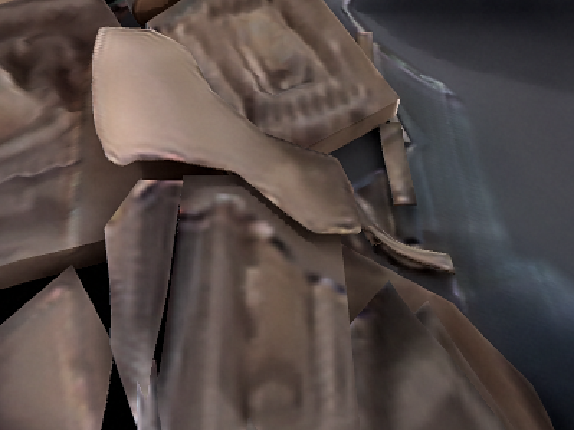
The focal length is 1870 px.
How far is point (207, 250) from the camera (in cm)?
69.1
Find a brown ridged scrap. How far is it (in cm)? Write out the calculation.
Pixel: (255, 289)
Edges: (164, 335), (350, 332)
Size in the image = sqrt((350 - 164)**2 + (335 - 332)**2) = 186 px
True size ~ 6.7 cm
Depth = focal length * true size / size in the image = 1870 * 6.7 / 186 = 67.4 cm
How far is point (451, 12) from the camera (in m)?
0.856
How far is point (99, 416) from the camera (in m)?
0.648
